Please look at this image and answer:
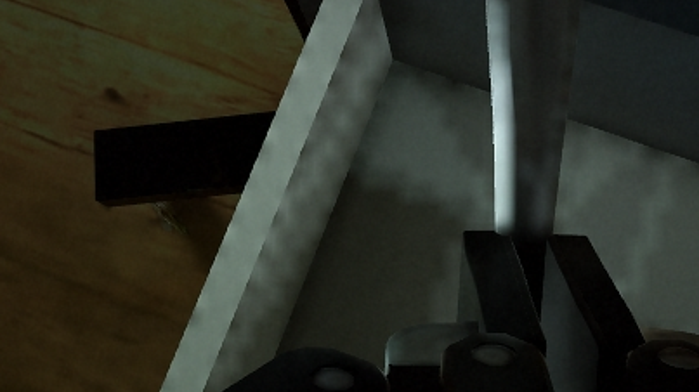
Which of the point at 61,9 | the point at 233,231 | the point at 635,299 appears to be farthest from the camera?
the point at 61,9

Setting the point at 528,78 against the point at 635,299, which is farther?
the point at 635,299

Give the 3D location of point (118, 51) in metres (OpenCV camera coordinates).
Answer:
(-0.262, -0.164, 1.264)

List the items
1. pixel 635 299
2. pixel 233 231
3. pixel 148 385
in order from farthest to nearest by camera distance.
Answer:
pixel 148 385 → pixel 635 299 → pixel 233 231

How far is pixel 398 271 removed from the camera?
413 millimetres

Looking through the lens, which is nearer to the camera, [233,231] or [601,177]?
[233,231]

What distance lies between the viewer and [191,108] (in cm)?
124.0

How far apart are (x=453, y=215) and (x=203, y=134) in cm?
71.3

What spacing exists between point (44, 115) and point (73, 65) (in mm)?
66

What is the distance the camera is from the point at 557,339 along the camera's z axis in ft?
0.51

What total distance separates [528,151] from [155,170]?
96.3 centimetres

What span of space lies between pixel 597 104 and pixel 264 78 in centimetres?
87.3

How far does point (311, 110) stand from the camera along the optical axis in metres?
0.34

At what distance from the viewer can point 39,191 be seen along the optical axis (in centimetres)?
124.0

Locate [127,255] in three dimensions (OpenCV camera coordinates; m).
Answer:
(-0.240, 0.065, 1.213)

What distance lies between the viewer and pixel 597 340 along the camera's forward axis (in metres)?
0.14

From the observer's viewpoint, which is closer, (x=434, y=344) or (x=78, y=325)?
(x=434, y=344)

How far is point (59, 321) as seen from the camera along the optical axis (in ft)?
3.96

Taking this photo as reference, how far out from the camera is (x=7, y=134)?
125.8 centimetres

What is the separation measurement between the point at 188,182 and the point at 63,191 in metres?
0.21

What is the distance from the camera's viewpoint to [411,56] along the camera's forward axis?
1.366 ft

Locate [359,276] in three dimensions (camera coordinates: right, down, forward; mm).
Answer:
(4, 30, 414)

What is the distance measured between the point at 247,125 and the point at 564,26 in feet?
3.11
